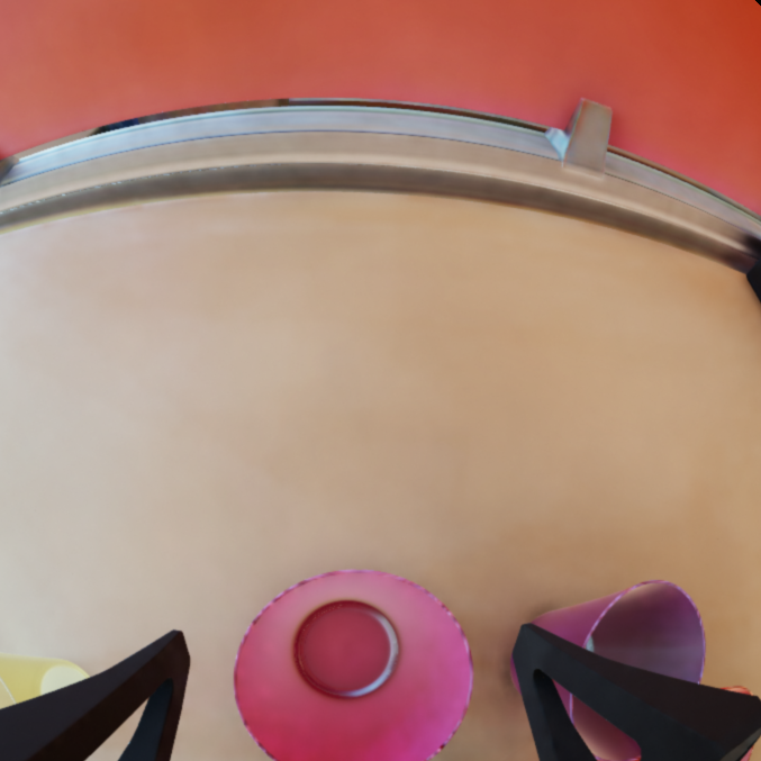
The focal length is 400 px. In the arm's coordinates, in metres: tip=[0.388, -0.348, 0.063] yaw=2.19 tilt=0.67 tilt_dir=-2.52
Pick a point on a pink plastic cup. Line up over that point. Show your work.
Pink plastic cup: pixel (340, 651)
Where the gripper would land: (344, 626)
Gap right in the picture ≈ -0.002 m
Gap up in the picture ≈ -0.013 m
Picture right, in the arm's axes = (cos(yaw), sin(yaw)) = (cos(2.19), sin(2.19)) = (-0.580, 0.814)
Picture up, in the arm's axes = (-sin(yaw), cos(yaw)) = (-0.814, -0.580)
Move = gap right * picture right + gap up * picture up = -0.002 * (-0.580, 0.814) + (-0.013) * (-0.814, -0.580) = (0.012, 0.006) m
New position = tip + move = (0.388, -0.348) + (0.012, 0.006) = (0.400, -0.342) m
Length of the move = sqrt(0.012^2 + 0.006^2) = 0.013 m
Lined up to begin with (within 0.02 m)? 0.013 < 0.02, so yes
